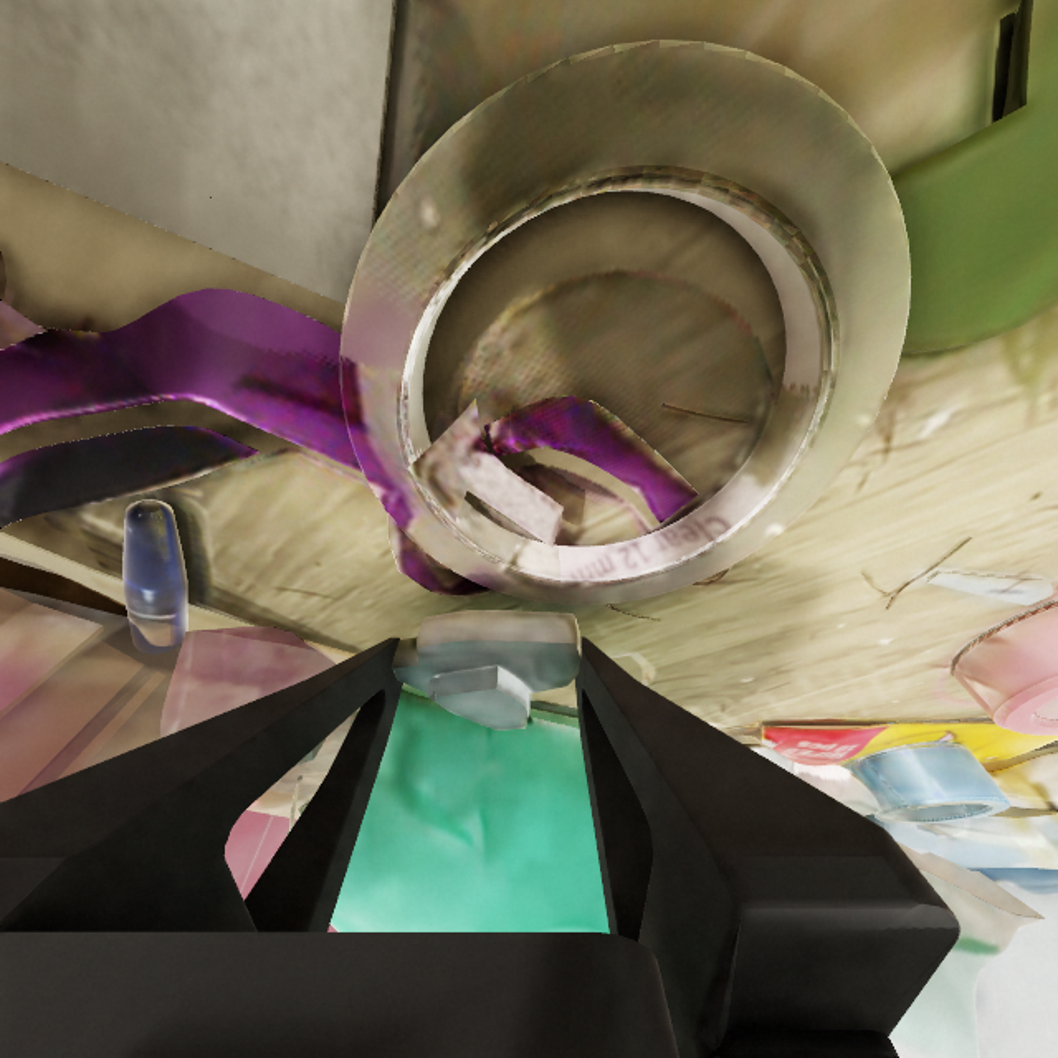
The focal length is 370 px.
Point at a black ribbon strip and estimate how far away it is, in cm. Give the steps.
Pixel: (109, 463)
Endpoints: (116, 433), (132, 495)
Size in the image = sqrt((132 - 116)**2 + (495 - 433)**2) = 64 px
Real size ~ 1.4 cm
Depth = focal length * real size / size in the image = 370 * 1.4 / 64 = 8.1 cm
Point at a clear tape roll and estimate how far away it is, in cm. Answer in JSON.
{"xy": [467, 184], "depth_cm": 4.5}
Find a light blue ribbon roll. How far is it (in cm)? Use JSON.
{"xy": [936, 781], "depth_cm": 18.1}
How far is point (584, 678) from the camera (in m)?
0.092
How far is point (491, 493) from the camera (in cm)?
7.6
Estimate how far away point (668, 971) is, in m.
0.044
